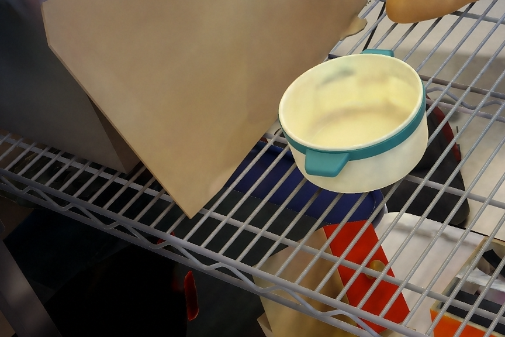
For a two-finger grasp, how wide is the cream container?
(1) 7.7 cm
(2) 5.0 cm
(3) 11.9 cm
(3) 11.9 cm
